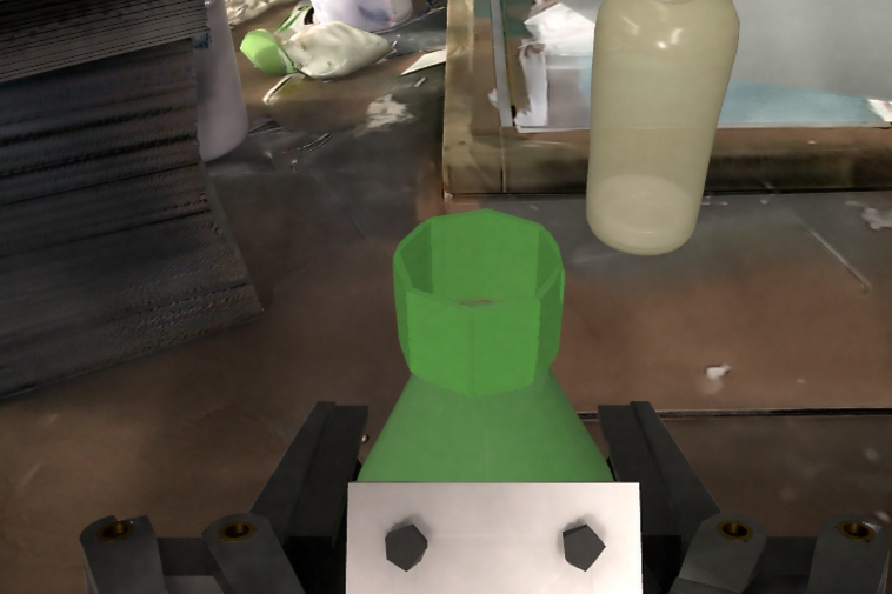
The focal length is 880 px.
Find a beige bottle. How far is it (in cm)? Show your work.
Position in the image: (634, 66)
Endpoints: (590, 109), (717, 122)
Apparent size = √((717 − 590)² + (122 − 109)²) = 128 px
Real size ≈ 7.8 cm
Distance = focal length × real size / apparent size = 880 × 7.8 / 128 = 53.6 cm
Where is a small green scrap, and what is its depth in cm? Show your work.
Position in the image: (268, 57)
Endpoints: (248, 33), (285, 73)
Apparent size = √((285 − 248)² + (73 − 33)²) = 54 px
Real size ≈ 4.9 cm
Distance = focal length × real size / apparent size = 880 × 4.9 / 54 = 79.9 cm
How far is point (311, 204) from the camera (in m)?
0.659
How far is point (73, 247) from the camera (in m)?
0.487
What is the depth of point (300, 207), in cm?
65.6
